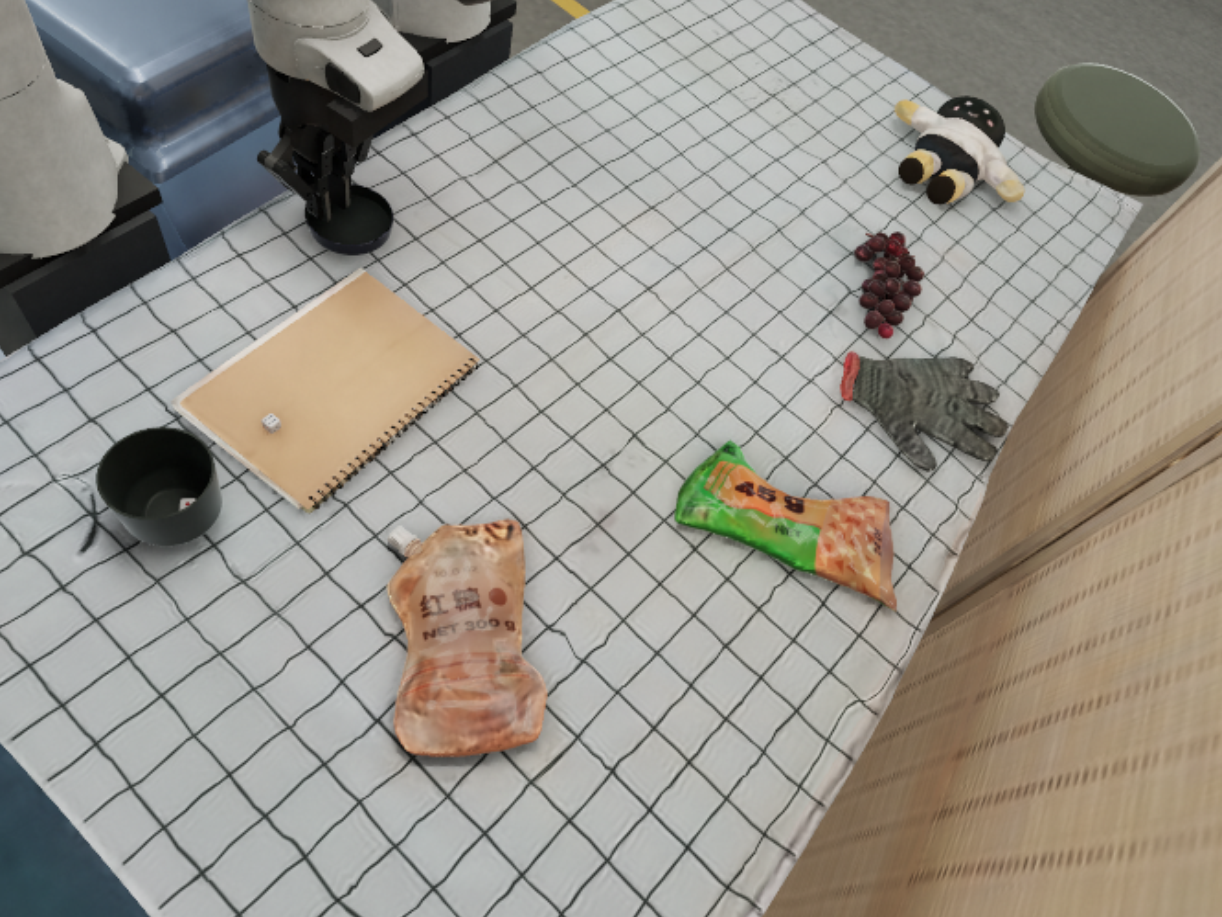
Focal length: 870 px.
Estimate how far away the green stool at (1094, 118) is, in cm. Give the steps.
True span ~ 29.5 cm
Opposite edges: (1038, 90), (1195, 169)
Span in pixels = sqrt((1195 - 1038)**2 + (169 - 90)**2) = 176 px
Depth = focal length * true span / span in pixels = 870 * 29.5 / 176 = 145.8 cm
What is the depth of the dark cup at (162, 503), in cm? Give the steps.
True span ~ 8.6 cm
Opposite edges: (144, 430), (173, 545)
Span in pixels = sqrt((173 - 144)**2 + (545 - 430)**2) = 119 px
Depth = focal length * true span / span in pixels = 870 * 8.6 / 119 = 62.9 cm
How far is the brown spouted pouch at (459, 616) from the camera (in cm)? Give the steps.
True span ~ 18.0 cm
Opposite edges: (449, 525), (475, 755)
Span in pixels = sqrt((475 - 449)**2 + (755 - 525)**2) = 231 px
Depth = focal length * true span / span in pixels = 870 * 18.0 / 231 = 67.8 cm
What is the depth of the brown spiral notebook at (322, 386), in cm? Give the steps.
True span ~ 21.0 cm
Opposite edges: (239, 460), (413, 307)
Span in pixels = sqrt((413 - 239)**2 + (460 - 307)**2) = 232 px
Depth = focal length * true span / span in pixels = 870 * 21.0 / 232 = 78.8 cm
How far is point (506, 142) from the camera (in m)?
0.95
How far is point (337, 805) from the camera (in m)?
0.59
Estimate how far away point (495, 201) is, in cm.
90.5
